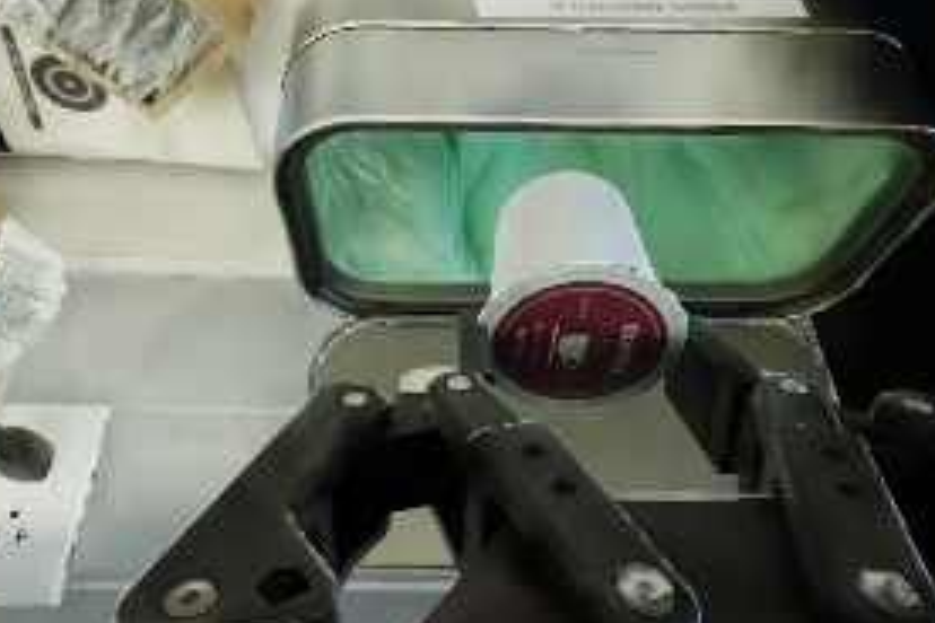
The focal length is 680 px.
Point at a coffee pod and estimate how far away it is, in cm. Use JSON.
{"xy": [557, 306], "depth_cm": 15.1}
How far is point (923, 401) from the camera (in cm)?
11.9
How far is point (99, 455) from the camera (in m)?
0.408
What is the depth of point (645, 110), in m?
0.215
